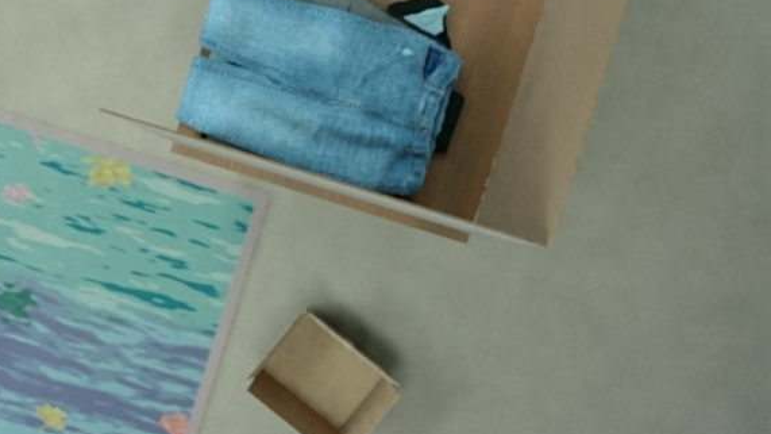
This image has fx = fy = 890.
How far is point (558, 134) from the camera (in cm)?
171.2
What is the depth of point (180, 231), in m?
3.055
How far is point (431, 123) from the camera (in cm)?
227.8
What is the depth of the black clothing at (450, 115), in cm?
230.3
